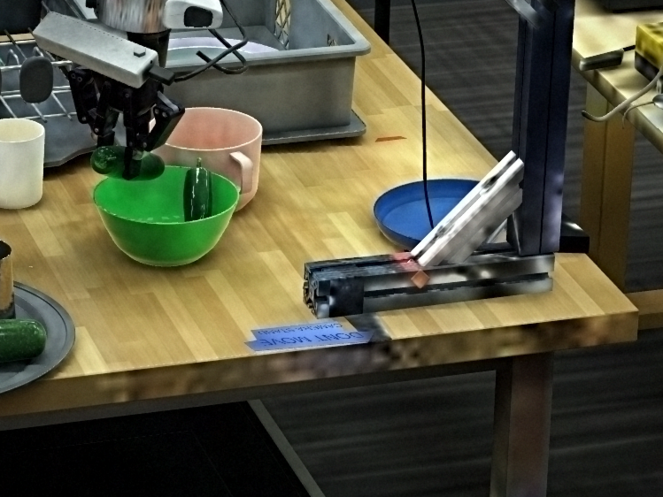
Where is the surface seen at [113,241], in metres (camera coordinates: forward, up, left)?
(3.546, 0.007, 0.235)

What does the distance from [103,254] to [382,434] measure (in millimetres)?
1273

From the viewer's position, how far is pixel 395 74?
4.030 m

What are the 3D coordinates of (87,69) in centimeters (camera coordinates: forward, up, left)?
(344.4, 18.8, 25.6)

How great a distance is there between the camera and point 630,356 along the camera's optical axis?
4976mm

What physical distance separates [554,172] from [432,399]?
4.789 feet

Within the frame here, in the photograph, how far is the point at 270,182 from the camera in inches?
145.98

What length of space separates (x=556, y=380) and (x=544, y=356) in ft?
4.763

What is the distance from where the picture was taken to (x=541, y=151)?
338.7 centimetres

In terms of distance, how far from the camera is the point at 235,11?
4.115 meters

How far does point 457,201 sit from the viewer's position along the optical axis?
3667 mm

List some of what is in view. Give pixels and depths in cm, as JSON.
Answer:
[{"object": "white mug", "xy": [18, 164], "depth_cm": 359.2}]

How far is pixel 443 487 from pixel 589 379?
0.419 meters

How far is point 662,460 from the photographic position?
15.320 feet

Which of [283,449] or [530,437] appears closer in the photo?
[530,437]

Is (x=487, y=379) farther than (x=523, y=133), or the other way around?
(x=487, y=379)

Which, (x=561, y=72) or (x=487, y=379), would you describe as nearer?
(x=561, y=72)

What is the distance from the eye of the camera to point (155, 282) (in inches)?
135.92
